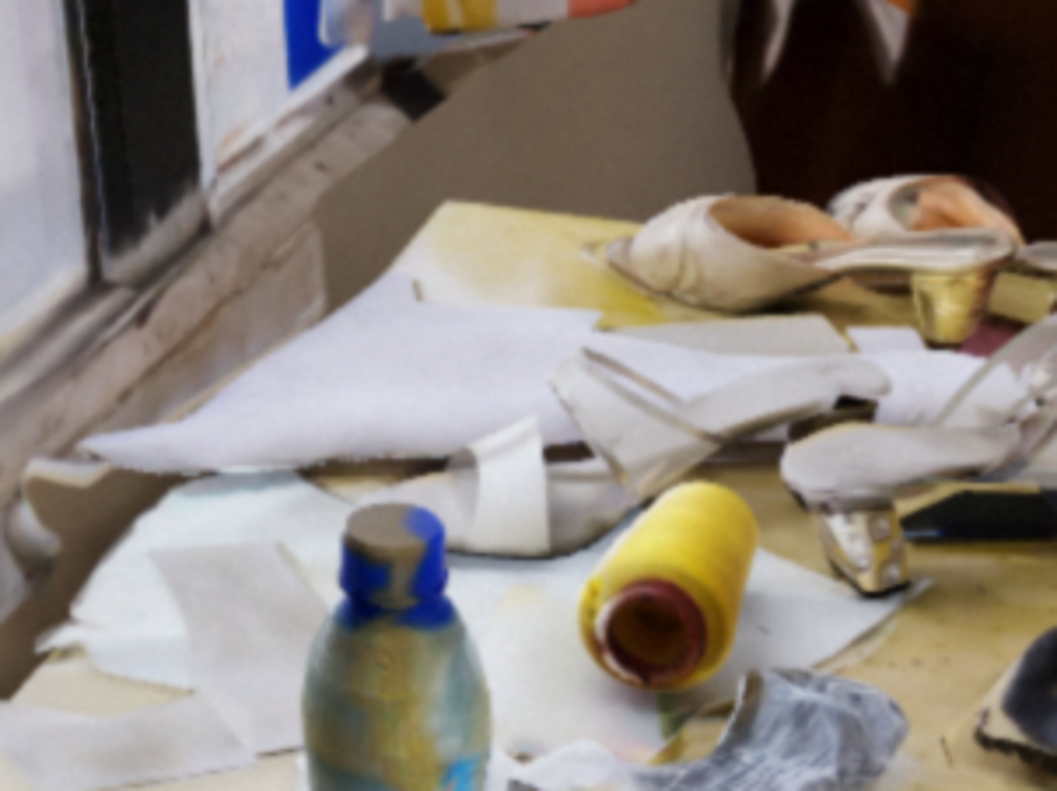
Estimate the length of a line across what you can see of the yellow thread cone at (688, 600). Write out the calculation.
Physical size ≈ 6.9 cm
Edges: (623, 535), (731, 643)
Size in pixels = √((731 - 623)² + (643 - 535)²) = 153 px
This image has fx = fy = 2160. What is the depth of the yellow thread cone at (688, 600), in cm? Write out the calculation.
Distance from the camera = focal length · physical size / size in pixels = 2160 · 6.9 / 153 = 97.4 cm
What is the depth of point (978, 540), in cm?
108.2
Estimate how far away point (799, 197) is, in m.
2.33
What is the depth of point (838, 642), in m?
0.99
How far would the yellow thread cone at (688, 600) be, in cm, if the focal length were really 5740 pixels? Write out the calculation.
Distance from the camera = focal length · physical size / size in pixels = 5740 · 6.9 / 153 = 258.9 cm
